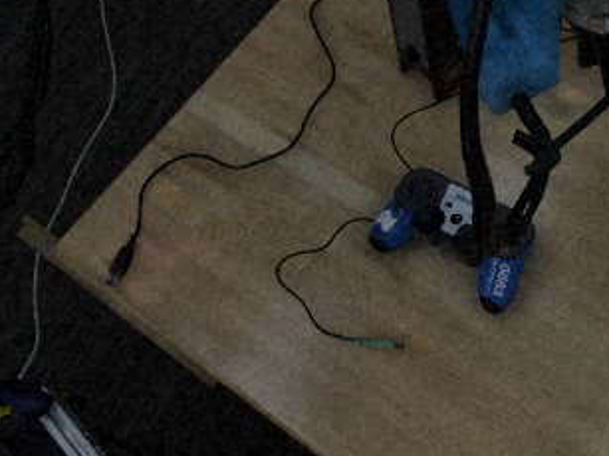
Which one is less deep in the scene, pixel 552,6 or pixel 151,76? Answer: Pixel 552,6
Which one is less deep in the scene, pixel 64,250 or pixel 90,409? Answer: Pixel 64,250
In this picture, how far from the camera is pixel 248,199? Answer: 853 millimetres
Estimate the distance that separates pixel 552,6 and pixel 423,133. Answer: 424 millimetres
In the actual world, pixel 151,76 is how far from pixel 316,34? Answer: 1549 millimetres
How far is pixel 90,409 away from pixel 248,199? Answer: 1257 millimetres
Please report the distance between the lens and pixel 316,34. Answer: 932 millimetres
